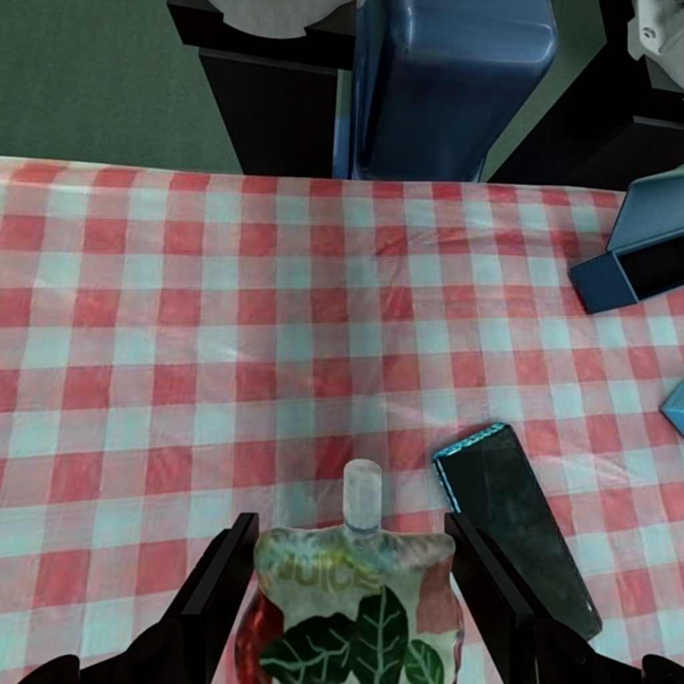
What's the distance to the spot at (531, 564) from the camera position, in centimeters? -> 16.4 centimeters
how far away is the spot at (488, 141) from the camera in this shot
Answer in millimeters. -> 329 millimeters
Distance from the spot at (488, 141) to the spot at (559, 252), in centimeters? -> 23.8 centimeters
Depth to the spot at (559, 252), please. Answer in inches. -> 8.7 inches
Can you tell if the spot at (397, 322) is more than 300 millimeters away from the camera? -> no
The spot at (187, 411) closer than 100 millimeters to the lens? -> no
